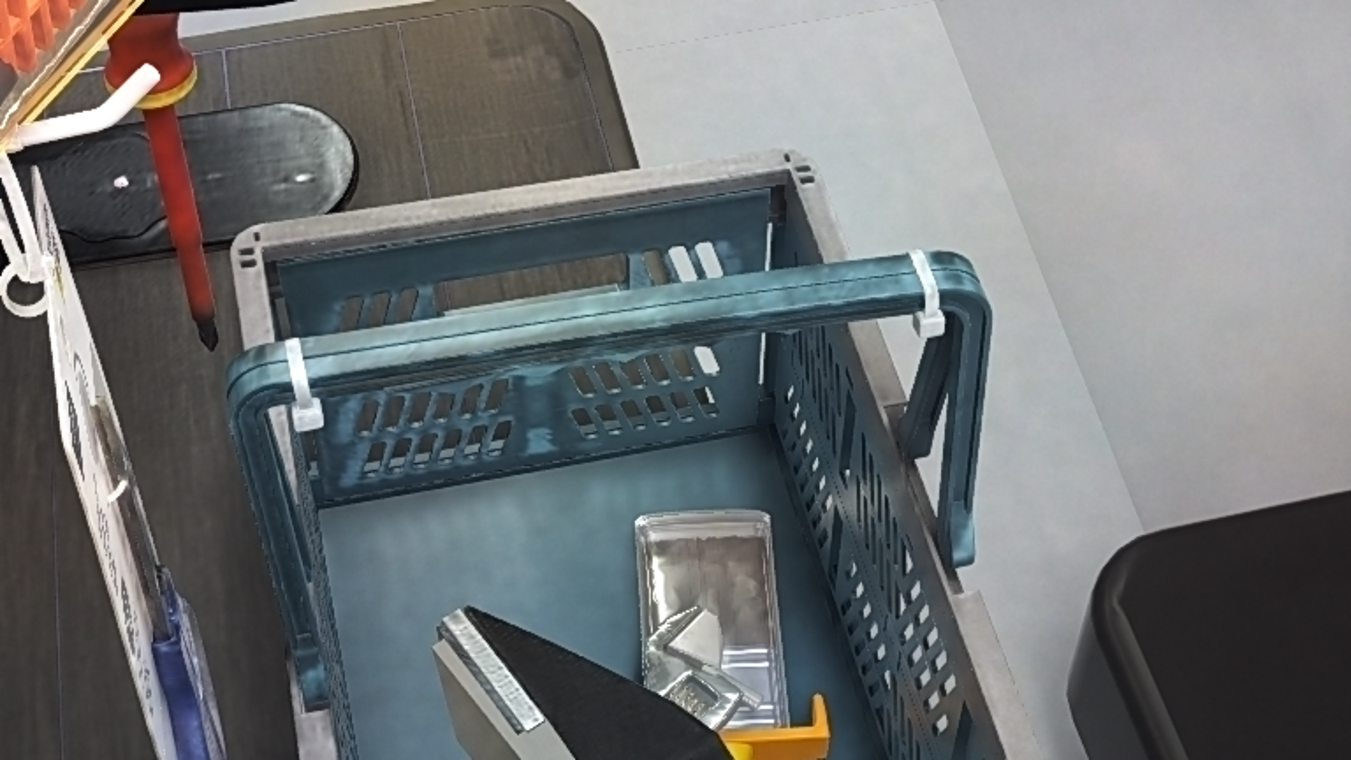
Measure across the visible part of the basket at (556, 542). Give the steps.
Real span ≈ 19.7 cm
Edges: (258, 527), (979, 445)
Span in pixels = √((979 - 258)² + (527 - 445)²) = 726 px
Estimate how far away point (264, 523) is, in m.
0.550
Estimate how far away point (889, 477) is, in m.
0.655
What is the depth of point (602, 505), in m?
0.806
